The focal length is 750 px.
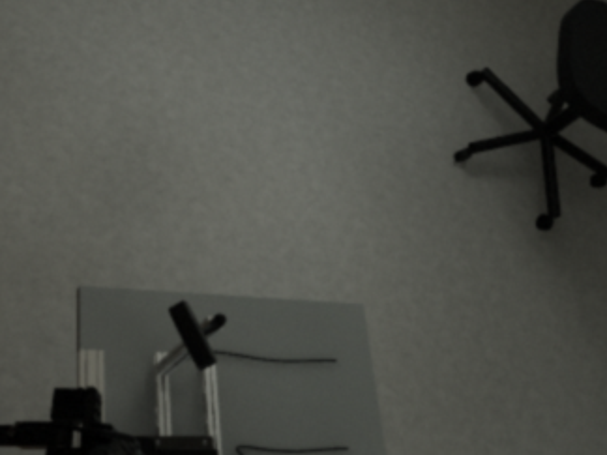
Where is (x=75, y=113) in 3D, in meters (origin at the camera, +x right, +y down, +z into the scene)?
(-0.665, -0.336, 2.139)

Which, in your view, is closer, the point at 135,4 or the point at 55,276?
the point at 55,276

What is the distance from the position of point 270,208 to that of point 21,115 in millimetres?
785

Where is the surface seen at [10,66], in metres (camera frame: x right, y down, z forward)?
(-0.852, -0.472, 2.106)

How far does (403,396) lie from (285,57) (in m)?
1.182

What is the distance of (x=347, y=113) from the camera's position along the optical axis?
2617 mm

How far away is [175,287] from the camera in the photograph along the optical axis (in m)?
2.047

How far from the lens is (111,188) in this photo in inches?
82.20

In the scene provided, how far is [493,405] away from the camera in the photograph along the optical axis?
2.366 m

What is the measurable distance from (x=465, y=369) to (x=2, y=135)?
153.5 centimetres

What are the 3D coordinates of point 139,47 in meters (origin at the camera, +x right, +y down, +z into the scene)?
(-0.518, -0.566, 2.345)

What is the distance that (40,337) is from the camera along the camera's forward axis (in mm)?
1812

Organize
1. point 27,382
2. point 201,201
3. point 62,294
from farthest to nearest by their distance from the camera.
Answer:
point 201,201, point 62,294, point 27,382

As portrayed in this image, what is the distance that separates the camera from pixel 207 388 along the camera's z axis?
4.077 feet

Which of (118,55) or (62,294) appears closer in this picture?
(62,294)

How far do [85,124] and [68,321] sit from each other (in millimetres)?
609

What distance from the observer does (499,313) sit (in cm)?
253.4

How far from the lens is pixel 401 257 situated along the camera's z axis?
2.454 m

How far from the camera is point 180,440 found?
118.0 centimetres

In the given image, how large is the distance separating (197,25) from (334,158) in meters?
0.628

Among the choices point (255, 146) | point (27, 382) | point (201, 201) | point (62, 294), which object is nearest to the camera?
point (27, 382)

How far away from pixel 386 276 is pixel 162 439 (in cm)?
133.0
